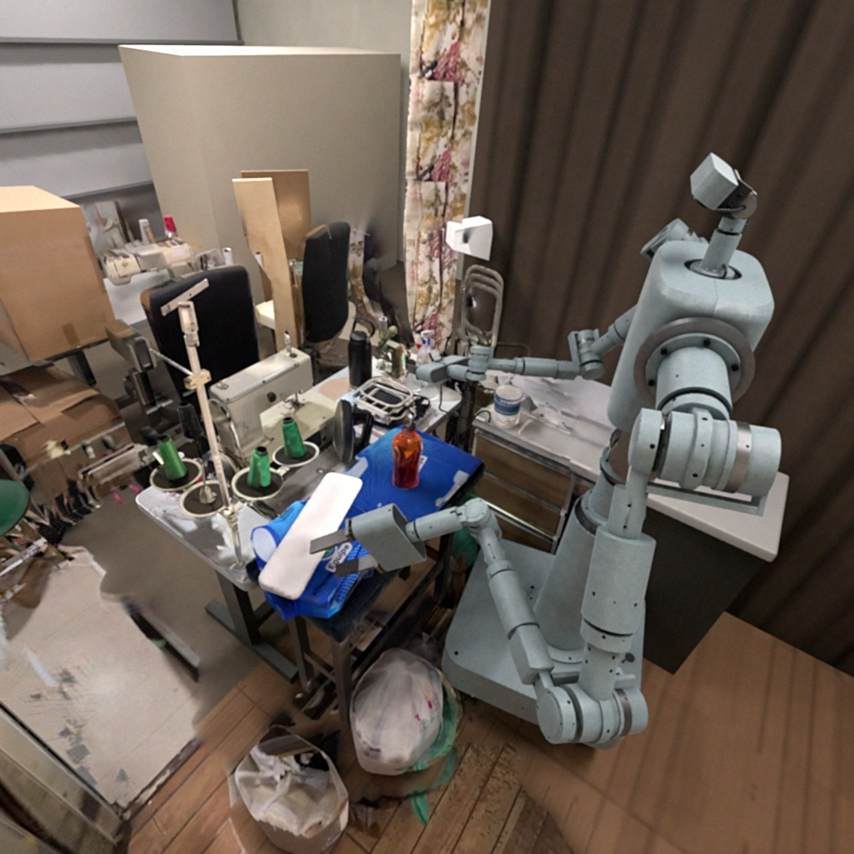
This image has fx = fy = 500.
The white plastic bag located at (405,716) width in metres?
0.26 m.
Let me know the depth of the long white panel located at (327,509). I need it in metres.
1.19 m.
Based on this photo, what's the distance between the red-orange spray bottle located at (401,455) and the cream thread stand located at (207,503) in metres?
0.49 m.
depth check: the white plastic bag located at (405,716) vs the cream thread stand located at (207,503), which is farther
The white plastic bag.
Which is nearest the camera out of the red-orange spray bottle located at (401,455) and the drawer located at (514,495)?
The red-orange spray bottle.
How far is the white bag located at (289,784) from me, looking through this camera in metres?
1.27 m.
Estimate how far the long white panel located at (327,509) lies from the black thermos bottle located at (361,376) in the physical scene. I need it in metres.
0.77 m.
